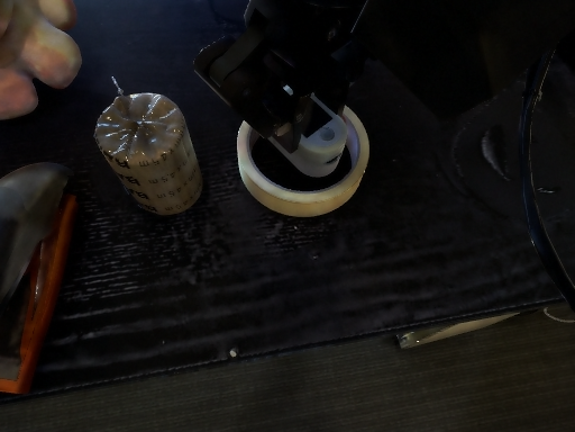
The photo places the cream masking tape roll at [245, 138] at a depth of 310 mm.
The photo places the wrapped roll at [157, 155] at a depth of 243 mm.
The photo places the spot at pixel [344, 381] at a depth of 955 mm.
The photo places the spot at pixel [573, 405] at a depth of 956 mm.
